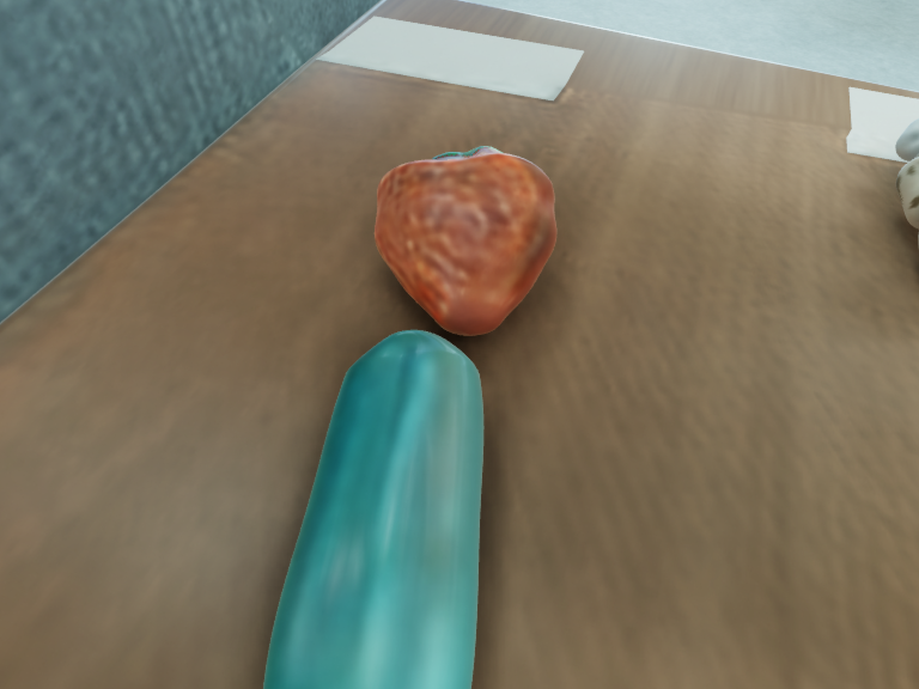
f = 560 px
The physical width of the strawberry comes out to 3.8cm.
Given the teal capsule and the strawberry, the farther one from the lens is the strawberry.
